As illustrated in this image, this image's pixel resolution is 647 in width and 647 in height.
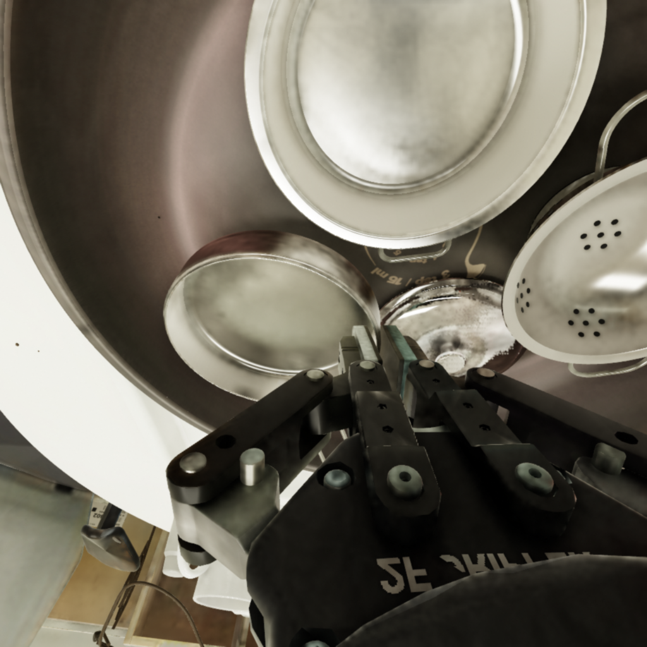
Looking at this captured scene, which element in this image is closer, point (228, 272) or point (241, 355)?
point (228, 272)

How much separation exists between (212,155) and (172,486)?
0.137 meters

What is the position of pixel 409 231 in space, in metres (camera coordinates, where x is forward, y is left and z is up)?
(0.140, -0.033, 0.036)

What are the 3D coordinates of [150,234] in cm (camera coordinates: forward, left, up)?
(17.7, 8.5, 4.4)

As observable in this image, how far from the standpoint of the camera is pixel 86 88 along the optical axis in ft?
0.399

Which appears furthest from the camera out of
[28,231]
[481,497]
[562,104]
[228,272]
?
[228,272]

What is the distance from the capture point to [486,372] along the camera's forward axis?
0.397 ft

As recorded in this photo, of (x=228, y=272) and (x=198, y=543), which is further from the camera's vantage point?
(x=228, y=272)

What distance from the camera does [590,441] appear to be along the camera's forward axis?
0.095 m

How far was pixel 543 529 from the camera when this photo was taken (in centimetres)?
6.6

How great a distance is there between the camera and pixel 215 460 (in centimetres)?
8.3

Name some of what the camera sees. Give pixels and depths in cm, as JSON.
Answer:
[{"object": "colander", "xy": [602, 319], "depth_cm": 17.6}]

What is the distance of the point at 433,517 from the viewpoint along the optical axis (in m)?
0.065

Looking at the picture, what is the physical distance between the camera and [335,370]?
0.202 metres

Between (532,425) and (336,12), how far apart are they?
0.148 meters

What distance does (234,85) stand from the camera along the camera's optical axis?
140mm

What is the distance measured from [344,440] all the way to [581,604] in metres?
0.063
